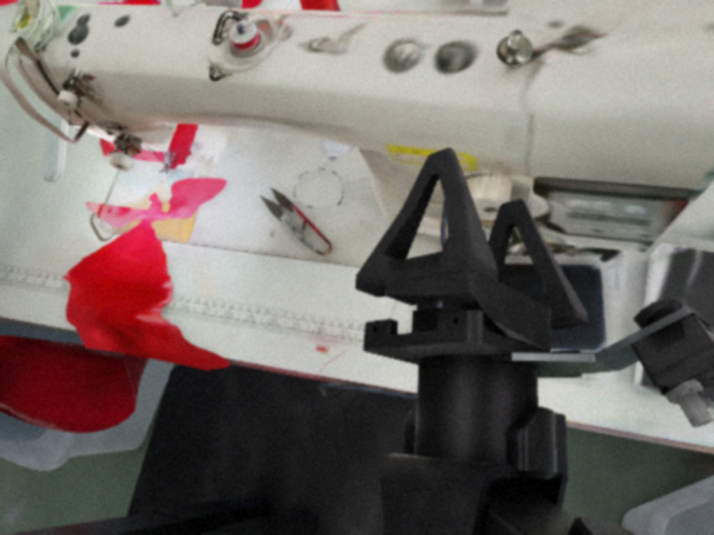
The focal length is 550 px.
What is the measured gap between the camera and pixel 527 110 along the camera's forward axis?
0.356 m

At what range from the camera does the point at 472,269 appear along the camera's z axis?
0.218 meters

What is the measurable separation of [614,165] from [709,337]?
0.213m

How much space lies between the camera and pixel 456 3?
0.657 meters

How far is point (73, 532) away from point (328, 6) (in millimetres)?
606

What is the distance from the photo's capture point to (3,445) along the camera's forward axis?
1048 mm

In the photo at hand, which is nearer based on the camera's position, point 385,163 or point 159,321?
point 385,163

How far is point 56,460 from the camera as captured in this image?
3.355 ft

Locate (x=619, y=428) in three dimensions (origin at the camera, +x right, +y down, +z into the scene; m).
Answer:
(0.226, 0.138, 0.469)

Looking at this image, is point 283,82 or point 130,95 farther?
point 130,95

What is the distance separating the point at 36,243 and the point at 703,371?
26.58 inches

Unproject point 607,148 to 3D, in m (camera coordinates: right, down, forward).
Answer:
(0.167, -0.079, 0.364)

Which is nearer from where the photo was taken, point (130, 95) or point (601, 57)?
point (601, 57)

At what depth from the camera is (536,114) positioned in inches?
14.04

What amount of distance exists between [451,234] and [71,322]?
0.508 metres

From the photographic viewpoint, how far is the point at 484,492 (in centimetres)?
21.1

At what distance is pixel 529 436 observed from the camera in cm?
22.8

